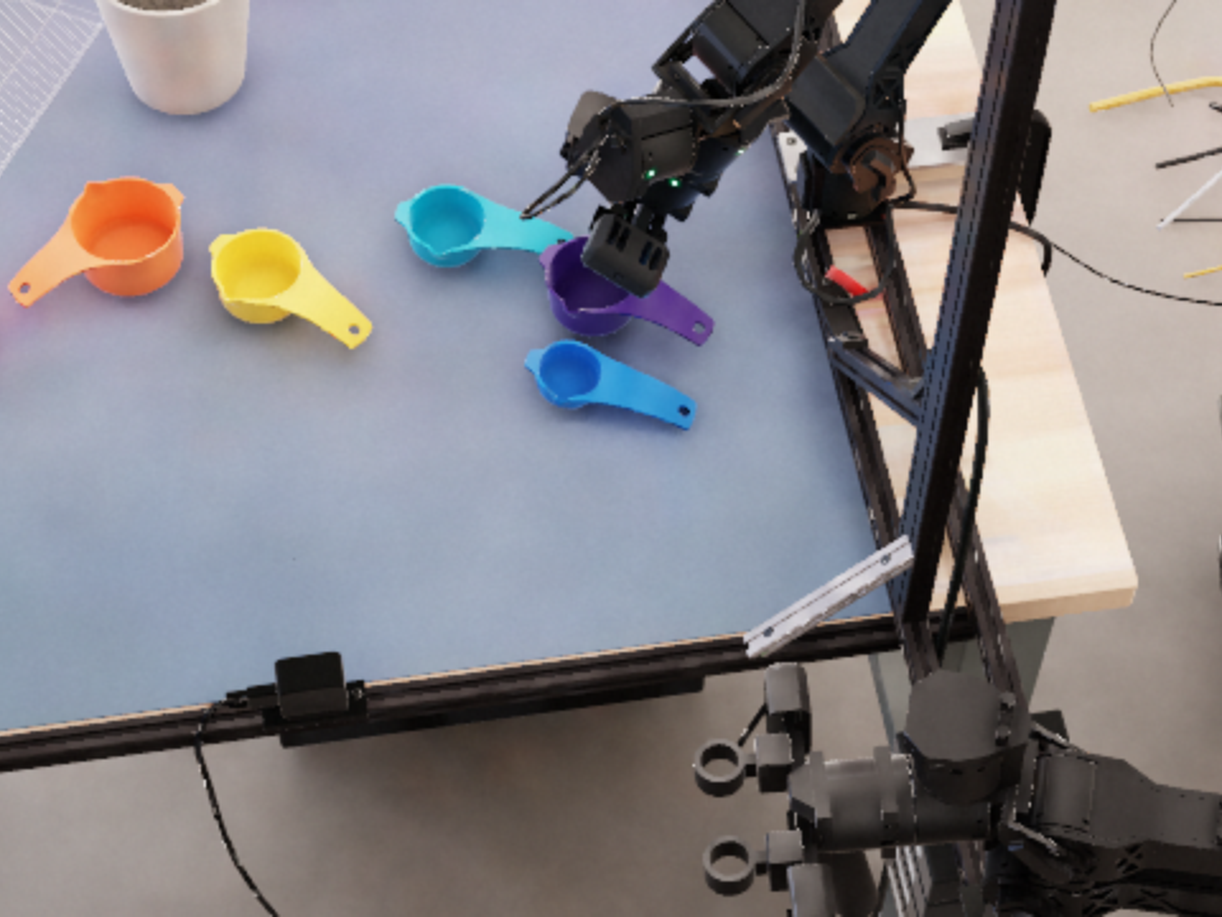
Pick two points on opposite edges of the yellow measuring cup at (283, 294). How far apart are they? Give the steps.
Physical size: about 6.4 cm
Opposite edges: (252, 323), (314, 267)
Size in the image = sqrt((314 - 252)^2 + (323 - 267)^2) = 84 px
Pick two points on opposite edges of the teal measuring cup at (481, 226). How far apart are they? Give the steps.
Physical size: about 11.9 cm
Opposite edges: (402, 226), (554, 226)
Size in the image = 554 - 402 = 152 px
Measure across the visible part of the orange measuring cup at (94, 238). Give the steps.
Physical size: about 8.6 cm
Opposite edges: (89, 182), (100, 289)
Size in the image = sqrt((100 - 89)^2 + (289 - 182)^2) = 108 px
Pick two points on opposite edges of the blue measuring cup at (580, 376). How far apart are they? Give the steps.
Physical size: about 12.6 cm
Opposite edges: (524, 366), (686, 396)
Size in the image = sqrt((686 - 524)^2 + (396 - 366)^2) = 165 px
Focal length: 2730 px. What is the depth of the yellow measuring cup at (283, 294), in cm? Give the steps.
Distance from the camera = focal length * physical size / size in the image = 2730 * 6.4 / 84 = 208.0 cm
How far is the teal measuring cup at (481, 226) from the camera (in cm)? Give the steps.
Distance from the camera = focal length * physical size / size in the image = 2730 * 11.9 / 152 = 213.7 cm
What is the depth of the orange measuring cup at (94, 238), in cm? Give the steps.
Distance from the camera = focal length * physical size / size in the image = 2730 * 8.6 / 108 = 217.4 cm
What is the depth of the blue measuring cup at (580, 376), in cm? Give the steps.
Distance from the camera = focal length * physical size / size in the image = 2730 * 12.6 / 165 = 208.5 cm
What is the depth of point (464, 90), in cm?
226.3
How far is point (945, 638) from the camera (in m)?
1.95
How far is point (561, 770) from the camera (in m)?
2.87
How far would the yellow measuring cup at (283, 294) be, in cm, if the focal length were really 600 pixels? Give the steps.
Distance from the camera = focal length * physical size / size in the image = 600 * 6.4 / 84 = 45.7 cm
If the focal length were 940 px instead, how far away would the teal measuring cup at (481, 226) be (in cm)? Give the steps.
Distance from the camera = focal length * physical size / size in the image = 940 * 11.9 / 152 = 73.6 cm
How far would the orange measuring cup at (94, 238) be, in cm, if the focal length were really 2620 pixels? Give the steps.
Distance from the camera = focal length * physical size / size in the image = 2620 * 8.6 / 108 = 208.6 cm
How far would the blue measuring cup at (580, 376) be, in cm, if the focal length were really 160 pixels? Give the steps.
Distance from the camera = focal length * physical size / size in the image = 160 * 12.6 / 165 = 12.2 cm
